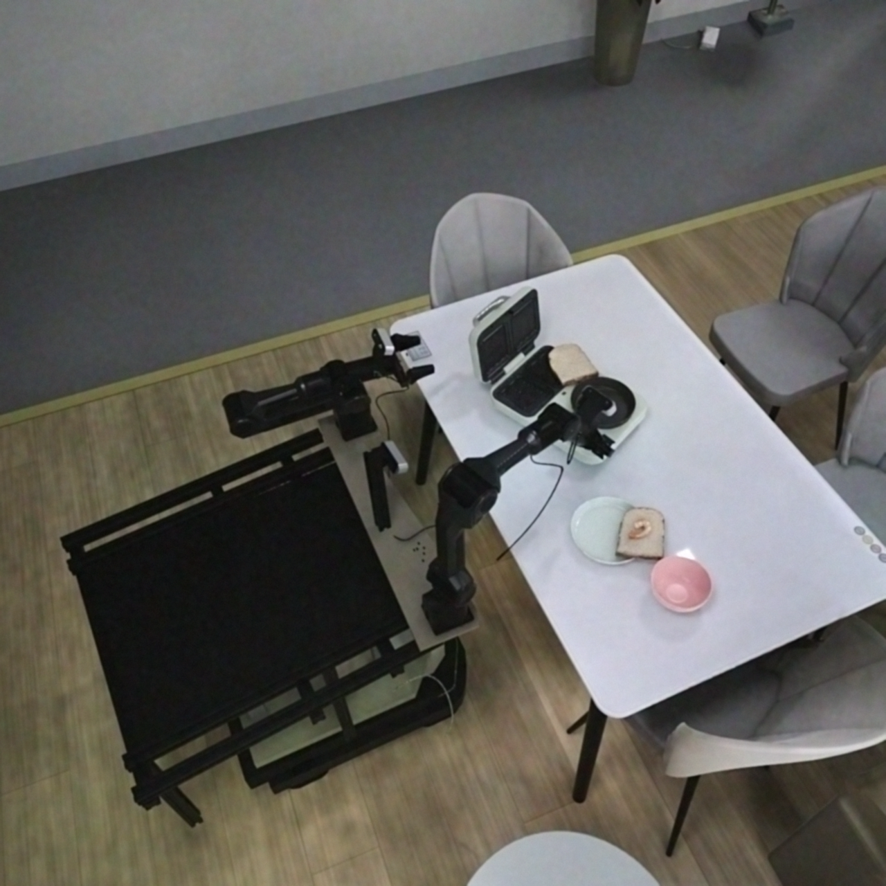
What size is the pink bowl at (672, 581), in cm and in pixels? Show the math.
Actual span ~ 12.8 cm
Opposite edges: (658, 561), (702, 604)
Span in pixels = sqrt((702 - 658)**2 + (604 - 561)**2) = 62 px
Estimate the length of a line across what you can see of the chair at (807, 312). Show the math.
Actual span ~ 72.1 cm
Opposite edges: (766, 402), (866, 189)
Span in pixels = sqrt((866 - 766)**2 + (402 - 189)**2) = 235 px
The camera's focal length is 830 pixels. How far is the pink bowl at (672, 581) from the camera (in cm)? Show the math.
Distance = focal length * actual span / span in pixels = 830 * 12.8 / 62 = 171.4 cm
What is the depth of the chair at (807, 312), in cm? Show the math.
Distance = focal length * actual span / span in pixels = 830 * 72.1 / 235 = 254.7 cm
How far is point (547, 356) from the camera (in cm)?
223.3
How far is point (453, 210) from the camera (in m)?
2.49
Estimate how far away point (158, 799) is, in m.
1.66
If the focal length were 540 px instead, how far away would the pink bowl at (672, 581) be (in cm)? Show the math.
Distance = focal length * actual span / span in pixels = 540 * 12.8 / 62 = 111.5 cm
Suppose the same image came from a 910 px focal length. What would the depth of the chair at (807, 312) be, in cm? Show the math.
Distance = focal length * actual span / span in pixels = 910 * 72.1 / 235 = 279.2 cm
